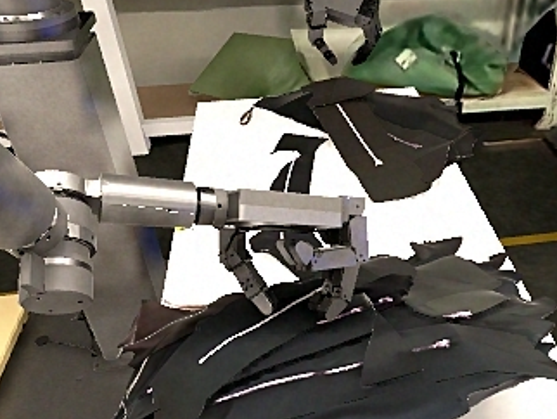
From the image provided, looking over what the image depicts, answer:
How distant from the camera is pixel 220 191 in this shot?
2.154ft

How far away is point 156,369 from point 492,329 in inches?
16.63

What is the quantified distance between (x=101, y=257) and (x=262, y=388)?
1.841 ft

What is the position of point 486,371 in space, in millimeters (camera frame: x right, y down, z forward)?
(229, 178, 605)

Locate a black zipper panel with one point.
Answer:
(192, 366)

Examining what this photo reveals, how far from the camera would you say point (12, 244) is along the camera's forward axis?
20.02 inches

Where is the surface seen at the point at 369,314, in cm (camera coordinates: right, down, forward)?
(11.6, 13.2, 72.4)

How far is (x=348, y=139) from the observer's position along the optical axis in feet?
4.257

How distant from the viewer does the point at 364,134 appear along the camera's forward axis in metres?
1.304

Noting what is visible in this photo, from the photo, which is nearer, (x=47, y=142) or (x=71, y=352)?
(x=47, y=142)

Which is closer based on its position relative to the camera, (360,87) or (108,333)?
(108,333)

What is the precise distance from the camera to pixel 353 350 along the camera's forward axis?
2.244ft

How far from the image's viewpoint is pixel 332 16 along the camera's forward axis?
1.369m

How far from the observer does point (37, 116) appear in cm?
98.0

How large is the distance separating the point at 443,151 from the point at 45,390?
3.080 ft

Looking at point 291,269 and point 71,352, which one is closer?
point 291,269

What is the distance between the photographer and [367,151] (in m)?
1.249

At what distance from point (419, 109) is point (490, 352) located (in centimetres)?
83.2
